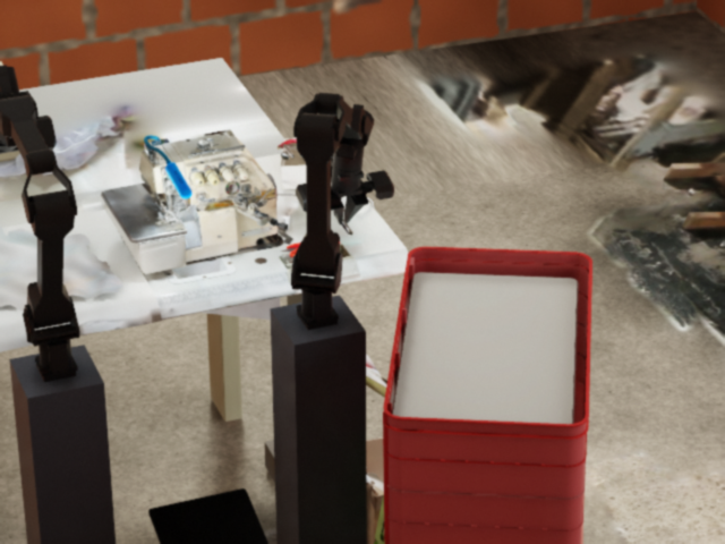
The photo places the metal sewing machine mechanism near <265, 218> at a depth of 14.3 feet.
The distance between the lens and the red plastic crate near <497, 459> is 12.7 feet.
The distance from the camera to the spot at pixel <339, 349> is 13.8 feet.
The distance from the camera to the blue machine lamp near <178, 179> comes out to 14.0 feet.
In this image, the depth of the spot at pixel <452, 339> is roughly 13.5 feet.
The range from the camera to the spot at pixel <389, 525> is 13.1 feet.
